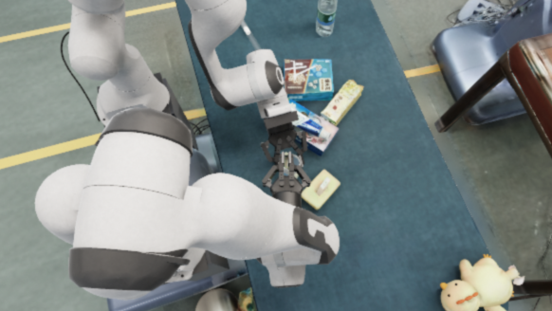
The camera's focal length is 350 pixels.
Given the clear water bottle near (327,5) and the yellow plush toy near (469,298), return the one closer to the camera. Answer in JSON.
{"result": "yellow plush toy"}
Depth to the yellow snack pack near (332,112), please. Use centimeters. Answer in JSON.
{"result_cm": 113.8}
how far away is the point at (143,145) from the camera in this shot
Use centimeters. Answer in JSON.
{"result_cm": 40.1}
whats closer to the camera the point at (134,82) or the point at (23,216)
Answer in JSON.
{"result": "point at (134,82)"}
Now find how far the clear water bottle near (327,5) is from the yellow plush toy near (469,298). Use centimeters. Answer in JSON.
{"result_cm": 98.1}
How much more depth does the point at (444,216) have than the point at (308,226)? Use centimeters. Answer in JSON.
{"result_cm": 48.6}
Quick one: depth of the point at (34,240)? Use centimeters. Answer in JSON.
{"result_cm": 178.5}
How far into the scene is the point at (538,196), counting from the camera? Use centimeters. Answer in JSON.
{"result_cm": 184.5}
